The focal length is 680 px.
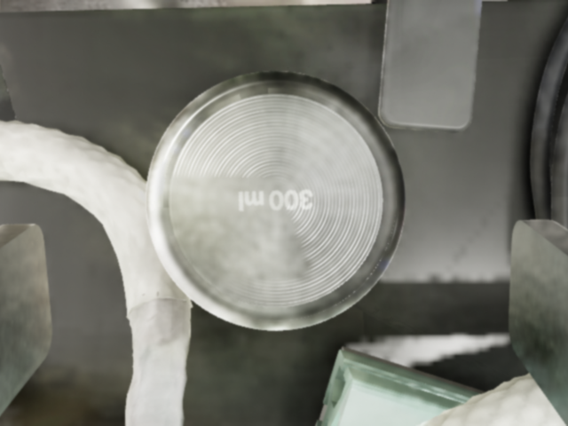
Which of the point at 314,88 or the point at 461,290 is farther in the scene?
the point at 461,290

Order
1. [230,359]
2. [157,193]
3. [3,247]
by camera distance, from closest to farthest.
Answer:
[3,247] → [157,193] → [230,359]

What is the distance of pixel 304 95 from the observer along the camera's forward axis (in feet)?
0.475

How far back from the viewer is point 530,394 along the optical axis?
0.149 metres

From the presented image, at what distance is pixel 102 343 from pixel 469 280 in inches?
4.62

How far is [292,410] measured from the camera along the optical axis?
0.698 feet

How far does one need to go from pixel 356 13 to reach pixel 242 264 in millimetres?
107

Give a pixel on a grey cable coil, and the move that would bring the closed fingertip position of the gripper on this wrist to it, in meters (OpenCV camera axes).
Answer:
(566,194), offset (0.085, -0.016, 0.083)

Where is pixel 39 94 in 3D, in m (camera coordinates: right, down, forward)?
(-0.077, -0.037, 0.215)

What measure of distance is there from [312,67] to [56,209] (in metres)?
0.093

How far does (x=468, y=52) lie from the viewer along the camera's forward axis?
8.23 inches

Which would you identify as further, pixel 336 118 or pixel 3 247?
pixel 336 118

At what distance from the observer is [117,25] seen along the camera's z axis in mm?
215

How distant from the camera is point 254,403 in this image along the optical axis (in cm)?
21.3

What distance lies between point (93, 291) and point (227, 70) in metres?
0.082

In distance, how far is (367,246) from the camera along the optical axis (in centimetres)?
14.5

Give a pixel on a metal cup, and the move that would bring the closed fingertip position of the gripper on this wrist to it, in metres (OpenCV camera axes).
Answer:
(292, 224), offset (0.002, -0.007, 0.027)

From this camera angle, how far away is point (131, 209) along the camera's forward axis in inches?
7.55

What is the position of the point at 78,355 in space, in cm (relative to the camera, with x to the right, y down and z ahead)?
(-6.5, 4.5, 21.3)
